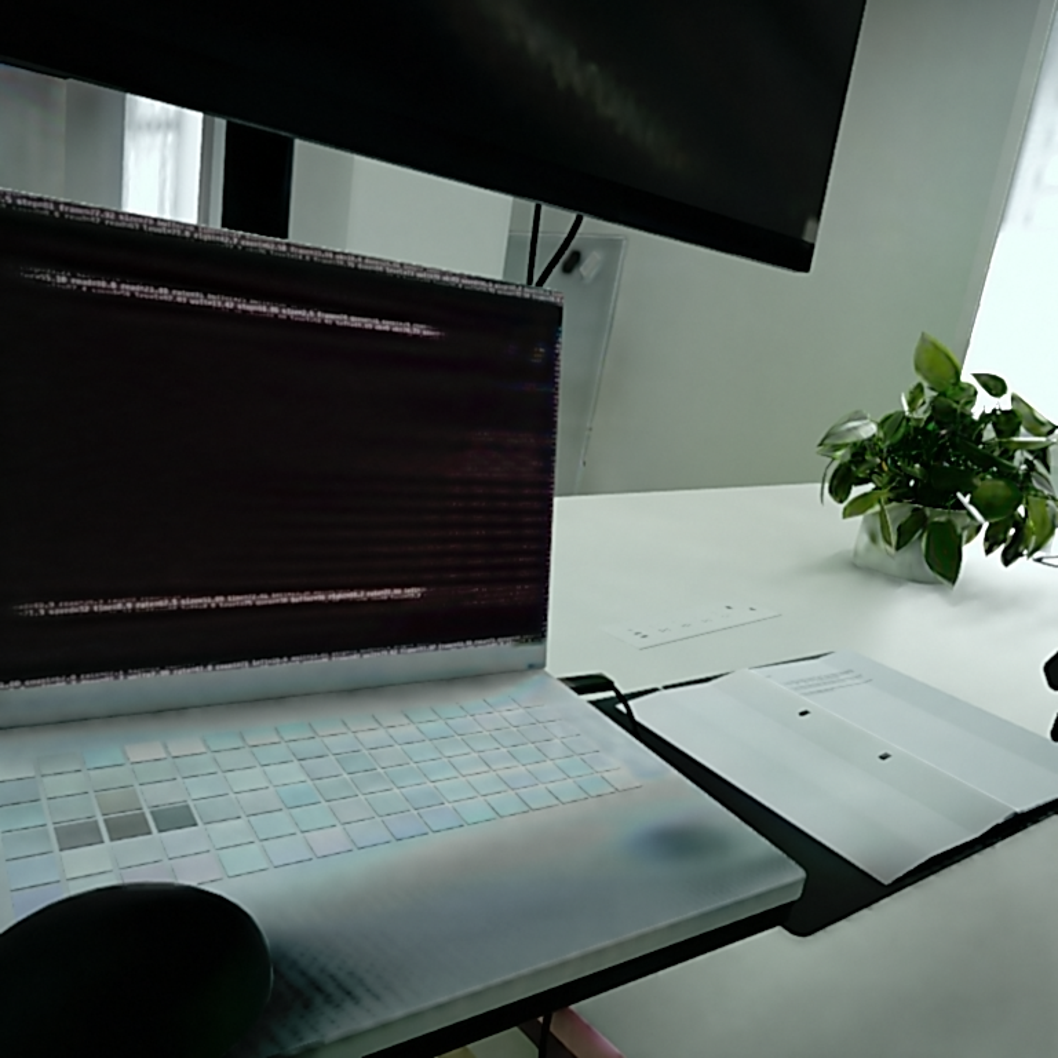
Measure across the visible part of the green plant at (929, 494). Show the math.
Real span ≈ 41.2 cm
Opposite edges: (861, 566), (1022, 398)
Span in the image = √((1022 − 861)² + (566 − 398)²) = 233 px
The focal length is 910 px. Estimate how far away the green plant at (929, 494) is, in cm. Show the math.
Distance = focal length × real span / span in the image = 910 × 41.2 / 233 = 160.9 cm
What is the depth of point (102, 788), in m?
0.395
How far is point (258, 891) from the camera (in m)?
0.351
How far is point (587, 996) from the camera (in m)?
0.362
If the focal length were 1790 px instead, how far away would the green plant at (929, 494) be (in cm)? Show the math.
Distance = focal length × real span / span in the image = 1790 × 41.2 / 233 = 316.5 cm
